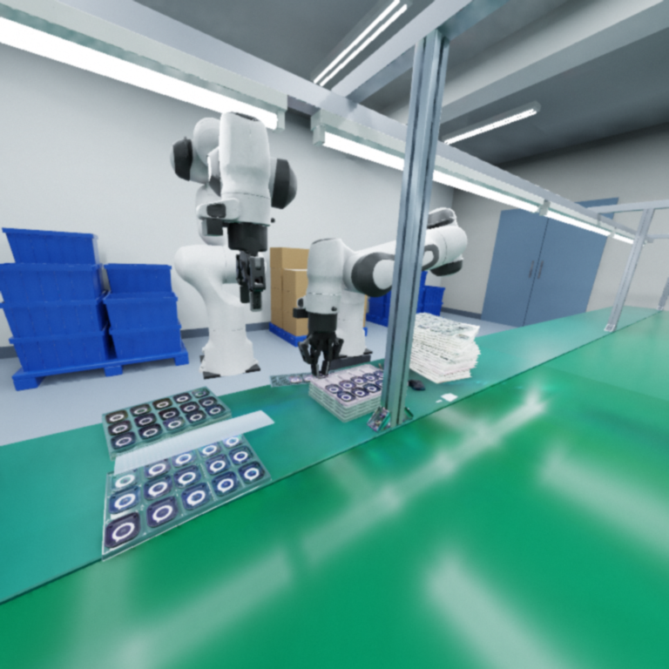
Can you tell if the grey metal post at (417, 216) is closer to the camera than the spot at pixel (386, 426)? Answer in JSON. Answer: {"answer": true}
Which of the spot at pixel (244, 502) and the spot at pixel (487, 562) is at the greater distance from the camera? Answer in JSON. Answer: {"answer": "spot at pixel (244, 502)"}
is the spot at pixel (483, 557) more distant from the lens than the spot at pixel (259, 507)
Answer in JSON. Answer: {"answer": false}
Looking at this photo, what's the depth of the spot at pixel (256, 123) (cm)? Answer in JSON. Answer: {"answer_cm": 46}
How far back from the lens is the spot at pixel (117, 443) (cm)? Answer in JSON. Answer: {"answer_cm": 51}
